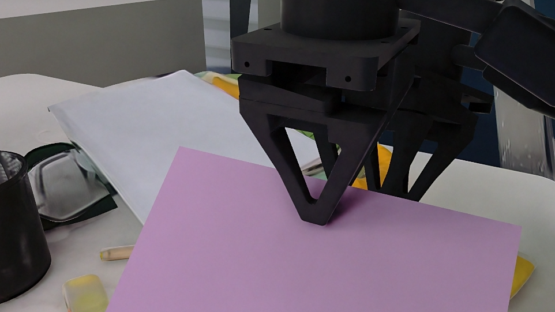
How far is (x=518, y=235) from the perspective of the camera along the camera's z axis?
208mm

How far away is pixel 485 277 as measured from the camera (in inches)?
8.06

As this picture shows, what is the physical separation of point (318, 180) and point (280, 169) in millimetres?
35

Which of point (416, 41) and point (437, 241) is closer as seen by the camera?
point (437, 241)

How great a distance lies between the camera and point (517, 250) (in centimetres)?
20.5

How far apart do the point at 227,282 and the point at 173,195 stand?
0.224 ft

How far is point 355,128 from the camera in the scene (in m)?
0.182

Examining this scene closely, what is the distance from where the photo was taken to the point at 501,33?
164mm

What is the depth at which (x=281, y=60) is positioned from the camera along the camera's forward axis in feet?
0.585

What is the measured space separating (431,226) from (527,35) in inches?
4.09

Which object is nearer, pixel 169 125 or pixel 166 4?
pixel 169 125

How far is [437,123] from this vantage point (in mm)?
322

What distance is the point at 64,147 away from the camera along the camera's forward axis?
470mm

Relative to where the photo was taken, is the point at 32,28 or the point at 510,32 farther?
the point at 32,28

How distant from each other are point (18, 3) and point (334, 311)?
1.261 m

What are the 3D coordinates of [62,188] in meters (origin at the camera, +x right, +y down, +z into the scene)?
(-0.209, 0.032, 0.435)

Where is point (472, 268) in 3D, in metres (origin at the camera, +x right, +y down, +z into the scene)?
(0.096, 0.055, 0.208)
